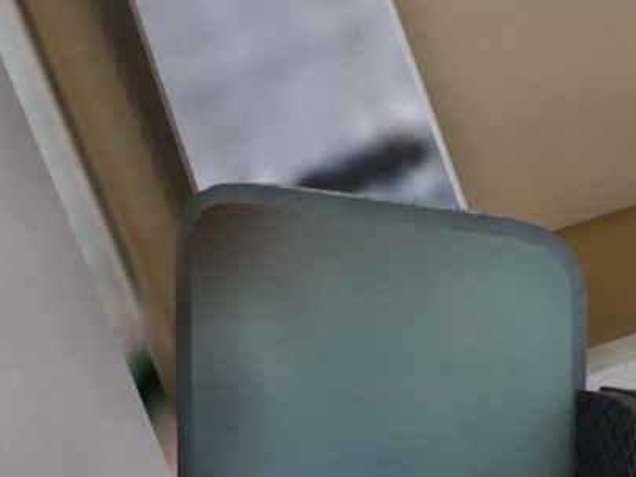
Comparing pixel [492, 157] and pixel [226, 324], the smaller distance from the camera belongs to pixel [226, 324].
The estimated distance from pixel [289, 30] to pixel [140, 325] is 6.6 cm.
From the look of it, pixel [429, 187] is 21.8 cm from the camera.
From the look of it, pixel [140, 325] is 18.5 cm from the camera.
